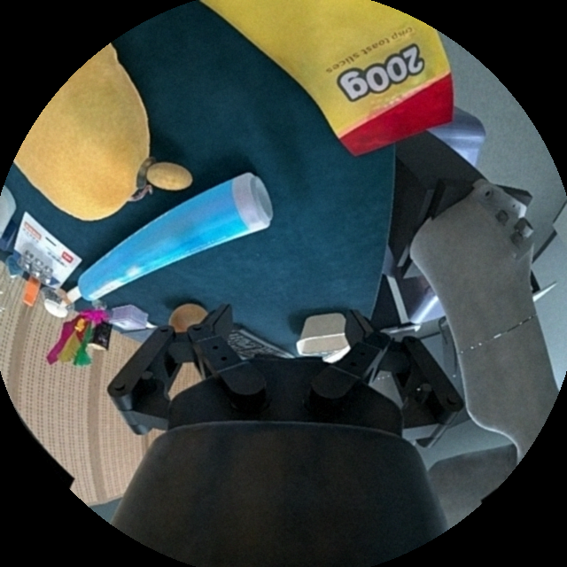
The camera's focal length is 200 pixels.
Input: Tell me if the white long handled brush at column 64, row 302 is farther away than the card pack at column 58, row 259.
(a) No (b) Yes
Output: (b) Yes
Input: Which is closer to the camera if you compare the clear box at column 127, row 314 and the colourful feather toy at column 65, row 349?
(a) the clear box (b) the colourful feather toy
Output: (b) the colourful feather toy
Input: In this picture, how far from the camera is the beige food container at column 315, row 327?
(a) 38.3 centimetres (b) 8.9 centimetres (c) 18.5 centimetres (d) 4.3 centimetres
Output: (a) 38.3 centimetres
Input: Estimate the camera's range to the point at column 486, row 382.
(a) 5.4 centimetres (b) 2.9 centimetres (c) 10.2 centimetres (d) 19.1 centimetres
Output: (c) 10.2 centimetres
